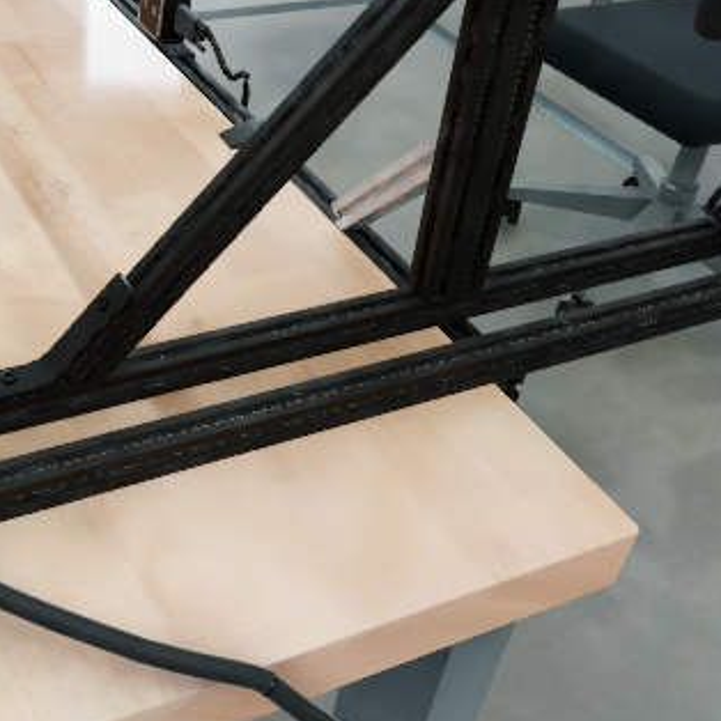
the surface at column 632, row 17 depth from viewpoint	2112 mm
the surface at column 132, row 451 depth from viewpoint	468 mm
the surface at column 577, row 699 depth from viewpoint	1437 mm
